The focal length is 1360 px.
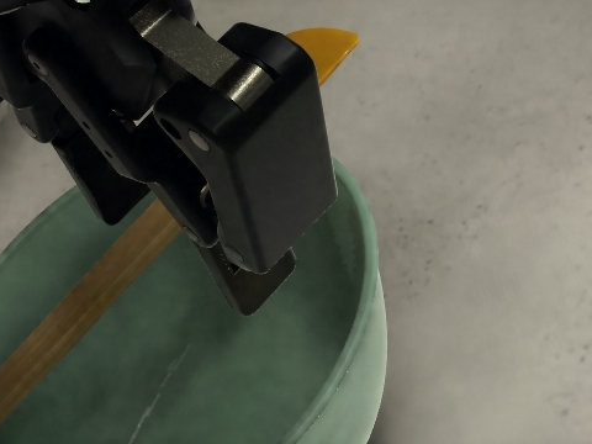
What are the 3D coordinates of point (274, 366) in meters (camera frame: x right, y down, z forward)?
(-0.008, 0.054, 0.512)

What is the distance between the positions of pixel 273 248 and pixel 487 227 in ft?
0.757

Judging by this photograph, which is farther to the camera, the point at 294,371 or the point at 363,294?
the point at 294,371

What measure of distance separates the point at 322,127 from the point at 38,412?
0.247 m

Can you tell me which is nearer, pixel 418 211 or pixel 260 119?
pixel 260 119

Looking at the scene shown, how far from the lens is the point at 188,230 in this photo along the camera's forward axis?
0.323 metres

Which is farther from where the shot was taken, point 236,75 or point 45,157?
point 45,157

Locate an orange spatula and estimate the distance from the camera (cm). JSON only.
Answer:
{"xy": [148, 231], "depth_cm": 45.6}

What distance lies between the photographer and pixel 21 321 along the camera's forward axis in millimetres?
501

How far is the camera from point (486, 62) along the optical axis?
0.580 metres

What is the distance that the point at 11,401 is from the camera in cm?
43.6

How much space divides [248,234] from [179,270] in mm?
231

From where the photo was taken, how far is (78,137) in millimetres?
367

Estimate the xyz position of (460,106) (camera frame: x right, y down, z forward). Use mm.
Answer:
(69, -48, 570)

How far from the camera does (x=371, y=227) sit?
0.422 meters

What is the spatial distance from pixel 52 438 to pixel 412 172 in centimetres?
18.0

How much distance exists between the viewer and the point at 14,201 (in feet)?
2.200

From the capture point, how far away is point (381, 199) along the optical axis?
0.556 m
